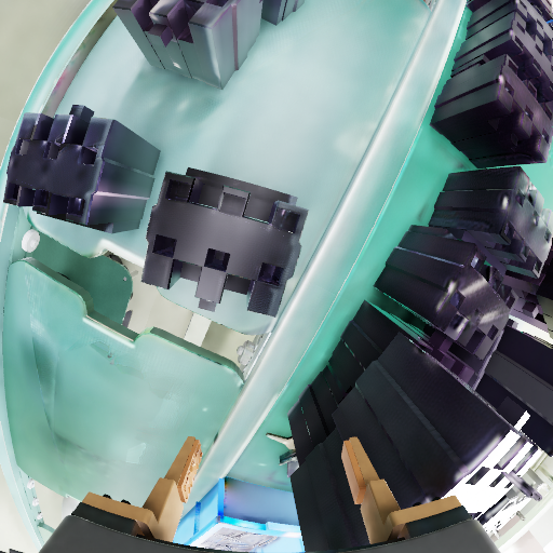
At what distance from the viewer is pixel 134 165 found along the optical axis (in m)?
0.23

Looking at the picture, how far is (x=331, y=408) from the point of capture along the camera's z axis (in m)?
0.29

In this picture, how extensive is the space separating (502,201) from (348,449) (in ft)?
0.87

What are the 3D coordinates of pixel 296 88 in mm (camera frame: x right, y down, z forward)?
(24, -223, 280)

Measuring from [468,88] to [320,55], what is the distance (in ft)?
0.61

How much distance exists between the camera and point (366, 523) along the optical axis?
8.0 cm

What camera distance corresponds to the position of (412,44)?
0.27m

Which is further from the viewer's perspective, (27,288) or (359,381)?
(27,288)

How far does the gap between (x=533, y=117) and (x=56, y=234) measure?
1.945 ft

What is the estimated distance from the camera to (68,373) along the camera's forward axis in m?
0.33

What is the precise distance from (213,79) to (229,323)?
286mm

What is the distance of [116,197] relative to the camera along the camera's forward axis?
0.21m

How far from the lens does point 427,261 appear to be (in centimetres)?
25.7

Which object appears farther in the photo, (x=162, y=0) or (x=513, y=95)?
(x=513, y=95)

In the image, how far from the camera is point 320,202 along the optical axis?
1.034ft

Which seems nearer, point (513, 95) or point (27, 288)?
point (513, 95)

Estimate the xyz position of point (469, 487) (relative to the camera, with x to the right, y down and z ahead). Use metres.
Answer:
(0.106, 0.116, 0.097)
